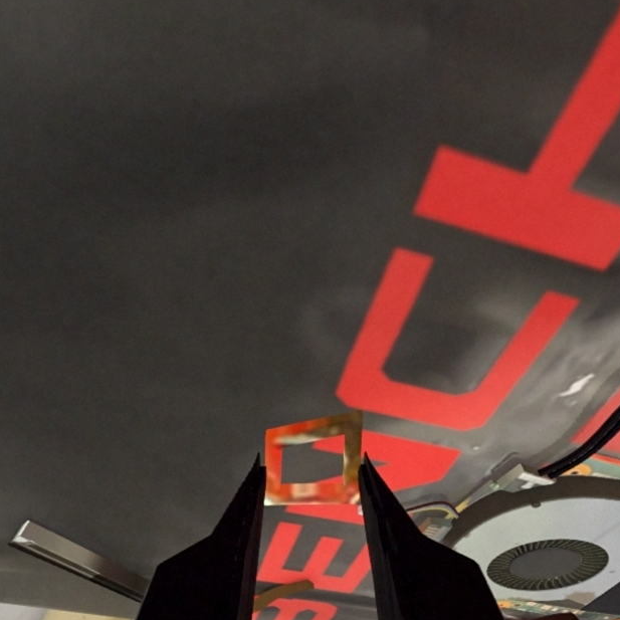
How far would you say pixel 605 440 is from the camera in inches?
4.62

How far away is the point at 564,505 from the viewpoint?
13.0cm

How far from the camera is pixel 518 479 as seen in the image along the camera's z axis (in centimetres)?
13.2

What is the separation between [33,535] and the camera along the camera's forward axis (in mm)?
165

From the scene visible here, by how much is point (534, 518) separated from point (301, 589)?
4.72 inches

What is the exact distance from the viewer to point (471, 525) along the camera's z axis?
0.141 metres

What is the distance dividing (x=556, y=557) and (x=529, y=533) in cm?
2.5

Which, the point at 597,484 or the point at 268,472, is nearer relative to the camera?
the point at 268,472

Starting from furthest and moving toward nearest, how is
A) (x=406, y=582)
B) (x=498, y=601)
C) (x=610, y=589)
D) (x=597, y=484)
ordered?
1. (x=498, y=601)
2. (x=610, y=589)
3. (x=597, y=484)
4. (x=406, y=582)

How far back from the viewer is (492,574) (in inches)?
6.40

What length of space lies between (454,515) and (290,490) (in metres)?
0.089

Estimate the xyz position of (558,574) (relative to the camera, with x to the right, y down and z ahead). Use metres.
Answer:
(0.101, 0.109, 0.160)

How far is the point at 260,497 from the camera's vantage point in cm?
7.7

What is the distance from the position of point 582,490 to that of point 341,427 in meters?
0.099

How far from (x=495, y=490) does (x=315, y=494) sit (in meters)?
0.084

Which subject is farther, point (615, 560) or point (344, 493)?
point (615, 560)

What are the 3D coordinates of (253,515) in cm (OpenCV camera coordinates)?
(-1.0, 3.6, 6.7)

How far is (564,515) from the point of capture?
0.439 feet

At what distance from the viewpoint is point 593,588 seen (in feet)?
0.537

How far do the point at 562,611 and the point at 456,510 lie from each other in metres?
0.117

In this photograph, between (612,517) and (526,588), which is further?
(526,588)

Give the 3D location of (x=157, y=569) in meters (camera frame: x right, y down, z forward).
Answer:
(-0.022, 0.037, 0.055)

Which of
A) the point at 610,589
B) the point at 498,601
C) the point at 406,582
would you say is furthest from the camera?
the point at 498,601
